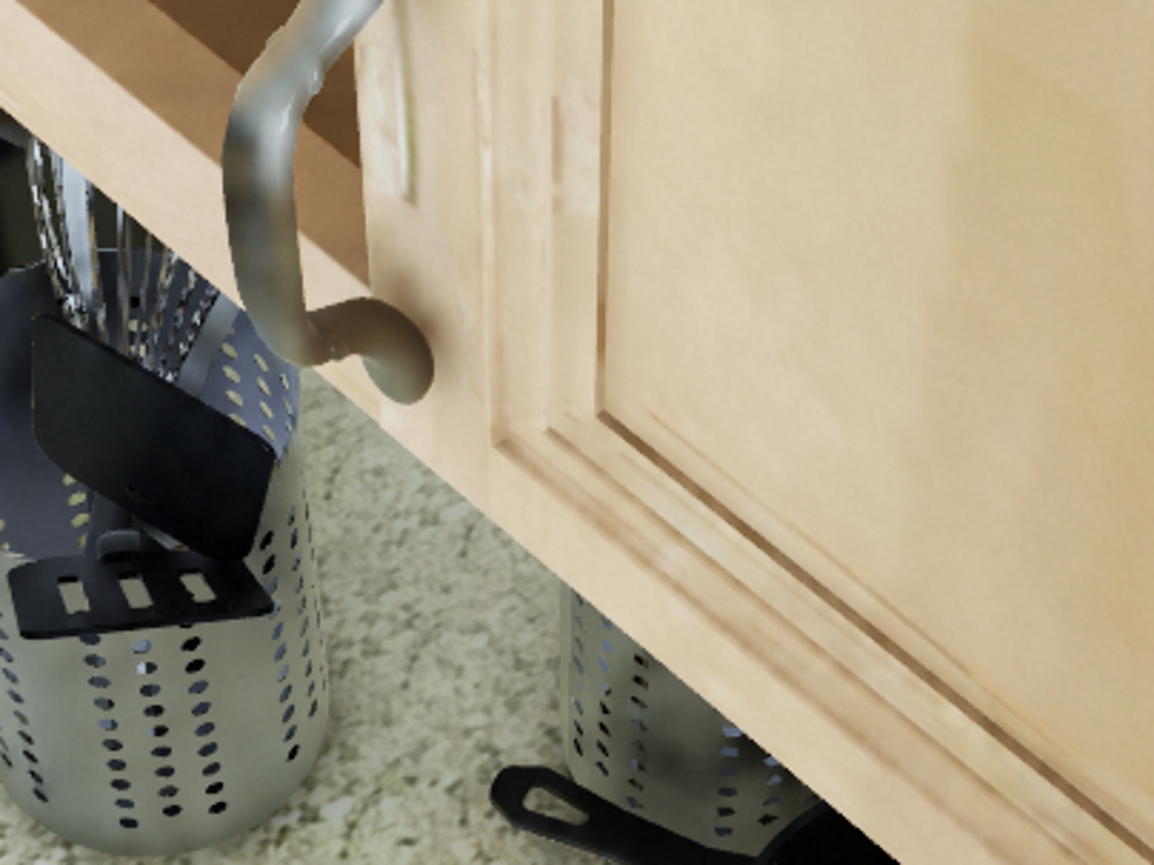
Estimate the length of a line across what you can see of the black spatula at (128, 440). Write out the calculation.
Real size ~ 7.2 cm
Endpoints: (31, 382), (260, 519)
Size in the image = sqrt((260 - 31)**2 + (519 - 382)**2) = 267 px
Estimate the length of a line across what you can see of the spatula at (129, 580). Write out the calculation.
Real size ~ 6.6 cm
Endpoints: (9, 593), (248, 568)
Size in the image = sqrt((248 - 9)**2 + (593 - 568)**2) = 240 px
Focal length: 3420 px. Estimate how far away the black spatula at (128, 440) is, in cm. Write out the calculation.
Distance = focal length * real size / size in the image = 3420 * 7.2 / 267 = 92.2 cm
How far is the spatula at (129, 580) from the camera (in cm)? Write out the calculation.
Distance = focal length * real size / size in the image = 3420 * 6.6 / 240 = 94.0 cm
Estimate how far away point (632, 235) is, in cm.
50.8
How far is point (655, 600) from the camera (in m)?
0.557
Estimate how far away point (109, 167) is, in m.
0.676
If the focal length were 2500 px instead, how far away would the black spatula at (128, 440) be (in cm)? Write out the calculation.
Distance = focal length * real size / size in the image = 2500 * 7.2 / 267 = 67.4 cm
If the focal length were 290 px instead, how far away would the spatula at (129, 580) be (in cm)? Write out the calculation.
Distance = focal length * real size / size in the image = 290 * 6.6 / 240 = 8.0 cm
